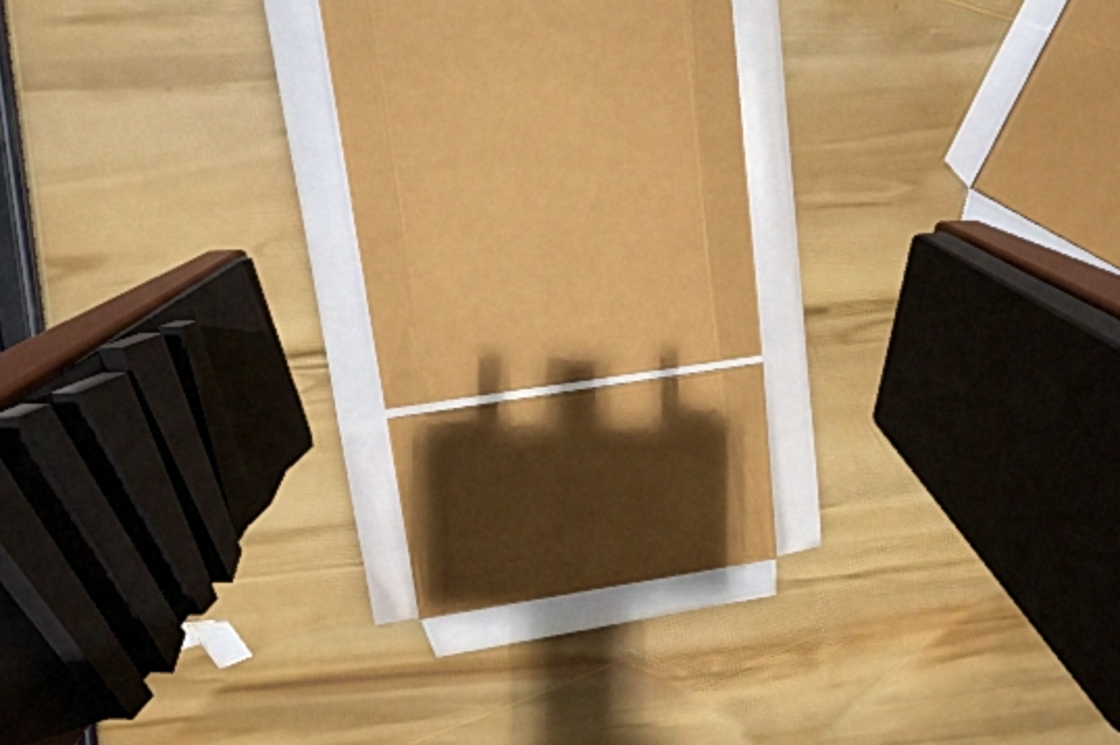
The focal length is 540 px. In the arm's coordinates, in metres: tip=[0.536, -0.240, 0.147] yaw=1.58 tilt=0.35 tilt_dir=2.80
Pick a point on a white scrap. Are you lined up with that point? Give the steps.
White scrap: pixel (219, 646)
Spot straight below the gripper: (538, 266)
Offset right in the image ≈ -0.170 m
Offset up in the image ≈ -0.184 m
Image right, in the arm's axes = (cos(yaw), sin(yaw)) = (cos(1.58), sin(1.58)) = (-0.009, 1.000)
Image up, in the arm's axes = (-sin(yaw), cos(yaw)) = (-1.000, -0.009)
Move = offset right × image right + offset up × image up = -0.170 × (-0.009, 1.000) + (-0.184) × (-1.000, -0.009) = (0.186, -0.168) m
Goal = tip + move = (0.536, -0.240) + (0.186, -0.168) = (0.722, -0.408) m
Distance to move = √(0.186² + (-0.168)²) = 0.251 m
Lined up (within 0.02 m)? 0.251 ≥ 0.02, so no
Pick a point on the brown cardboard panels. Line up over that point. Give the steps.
Brown cardboard panels: pixel (629, 88)
Spot straight below the gripper: (538, 266)
Offset right in the image ≈ 0.049 m
Offset up in the image ≈ 0.084 m
Image right, in the arm's axes = (cos(yaw), sin(yaw)) = (cos(1.58), sin(1.58)) = (-0.009, 1.000)
Image up, in the arm's axes = (-sin(yaw), cos(yaw)) = (-1.000, -0.009)
Move = offset right × image right + offset up × image up = 0.049 × (-0.009, 1.000) + 0.084 × (-1.000, -0.009) = (-0.084, 0.048) m
Goal = tip + move = (0.536, -0.240) + (-0.084, 0.048) = (0.452, -0.192) m
Distance to move = √((-0.084)² + 0.048²) = 0.097 m
Lined up already (within 0.02 m)? 0.097 ≥ 0.02, so no
